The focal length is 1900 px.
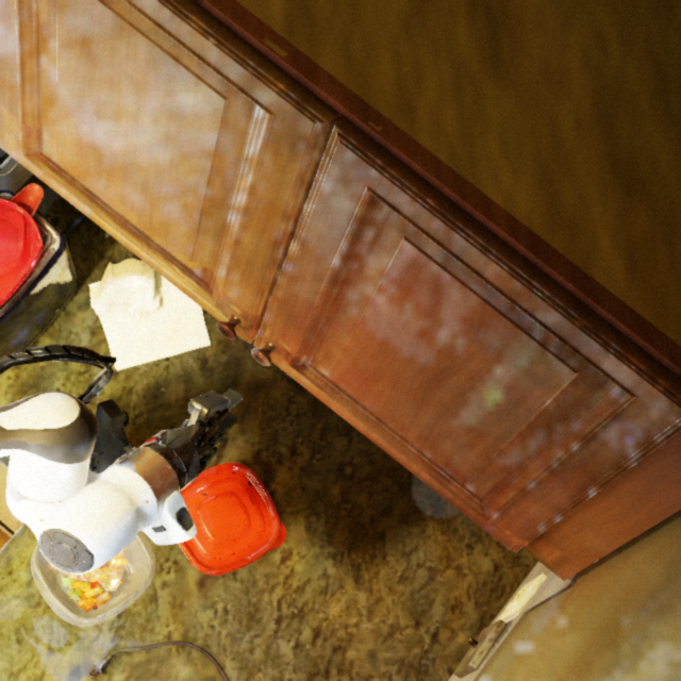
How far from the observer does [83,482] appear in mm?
2292

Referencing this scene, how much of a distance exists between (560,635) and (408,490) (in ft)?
2.57

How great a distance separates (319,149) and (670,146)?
1.094ft

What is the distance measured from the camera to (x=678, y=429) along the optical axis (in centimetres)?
180.1

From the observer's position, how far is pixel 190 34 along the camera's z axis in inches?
70.79

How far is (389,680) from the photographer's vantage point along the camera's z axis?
9.471ft

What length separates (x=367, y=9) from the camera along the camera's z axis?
5.862ft

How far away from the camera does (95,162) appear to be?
2.29 metres

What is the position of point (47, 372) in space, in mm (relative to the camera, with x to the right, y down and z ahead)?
(-453, 50, 2942)

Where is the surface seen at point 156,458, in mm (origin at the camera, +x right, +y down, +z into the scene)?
(-225, 144, 2326)

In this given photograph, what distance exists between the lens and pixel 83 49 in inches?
79.37

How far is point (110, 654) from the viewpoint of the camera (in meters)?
2.83

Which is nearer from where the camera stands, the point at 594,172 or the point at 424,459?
the point at 594,172

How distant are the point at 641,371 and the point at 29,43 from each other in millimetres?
806

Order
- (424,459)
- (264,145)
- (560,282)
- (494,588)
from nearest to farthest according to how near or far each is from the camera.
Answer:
(560,282)
(264,145)
(424,459)
(494,588)

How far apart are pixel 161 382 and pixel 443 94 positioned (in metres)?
1.28

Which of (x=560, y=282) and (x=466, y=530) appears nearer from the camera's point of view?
(x=560, y=282)
